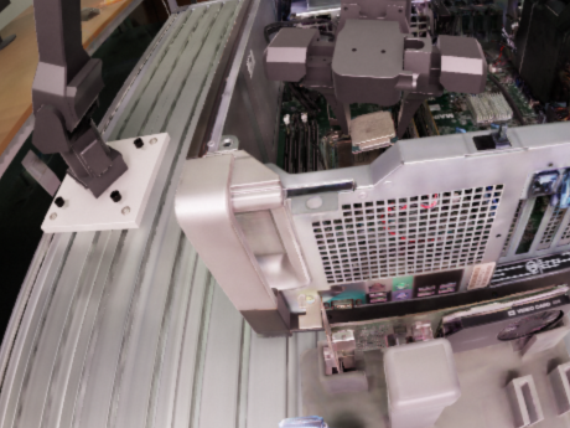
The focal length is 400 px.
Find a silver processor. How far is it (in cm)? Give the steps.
Location: (369, 137)
Edges: (350, 136), (395, 125)
Apparent span = √((395 - 350)² + (136 - 125)²) = 46 px
Real span ≈ 4.4 cm
Depth = focal length × real span / apparent span = 400 × 4.4 / 46 = 38.3 cm
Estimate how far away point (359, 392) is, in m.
0.26
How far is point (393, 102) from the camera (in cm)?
28.0
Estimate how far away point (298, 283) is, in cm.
27.9
